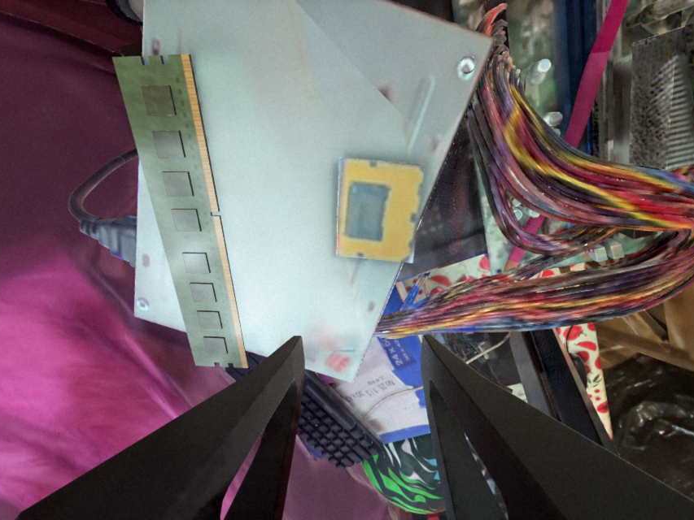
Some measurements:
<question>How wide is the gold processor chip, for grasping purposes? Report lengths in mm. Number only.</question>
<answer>30</answer>
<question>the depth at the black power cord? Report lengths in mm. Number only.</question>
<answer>223</answer>
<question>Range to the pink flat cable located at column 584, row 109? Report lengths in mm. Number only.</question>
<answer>146</answer>
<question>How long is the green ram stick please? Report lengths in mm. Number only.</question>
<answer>130</answer>
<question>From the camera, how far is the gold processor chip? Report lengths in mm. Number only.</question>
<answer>117</answer>
